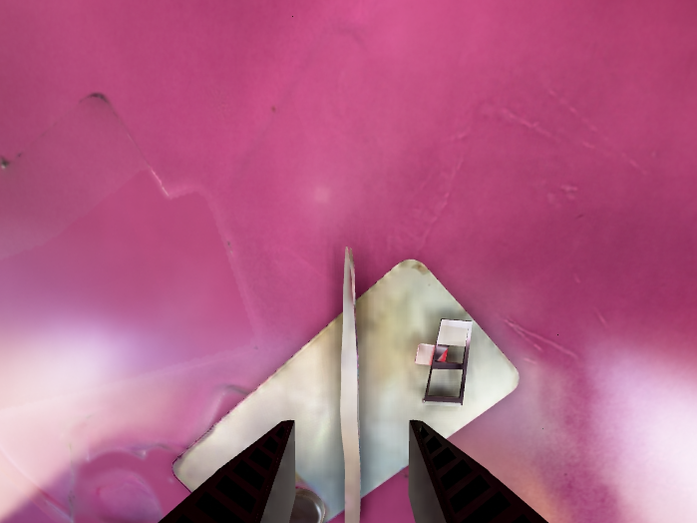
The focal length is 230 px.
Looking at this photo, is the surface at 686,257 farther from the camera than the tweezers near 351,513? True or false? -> False
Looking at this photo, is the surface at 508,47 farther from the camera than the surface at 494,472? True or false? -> False
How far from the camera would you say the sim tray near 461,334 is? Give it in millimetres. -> 94
